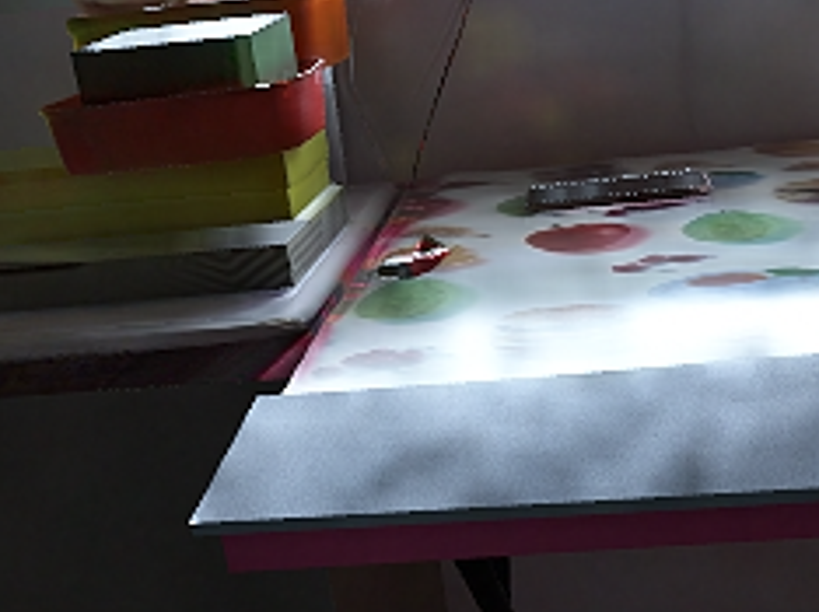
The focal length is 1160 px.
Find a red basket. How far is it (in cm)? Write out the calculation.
Pixel: (138, 145)
Opposite edges: (55, 143), (324, 101)
Apparent size = √((324 − 55)² + (143 − 101)²) = 272 px
Real size ≈ 22.6 cm
Depth = focal length × real size ÷ apparent size = 1160 × 22.6 ÷ 272 = 96.4 cm
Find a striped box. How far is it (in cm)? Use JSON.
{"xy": [267, 257], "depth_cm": 92.7}
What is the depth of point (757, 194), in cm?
102.5
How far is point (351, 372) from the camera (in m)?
0.722
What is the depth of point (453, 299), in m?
0.839
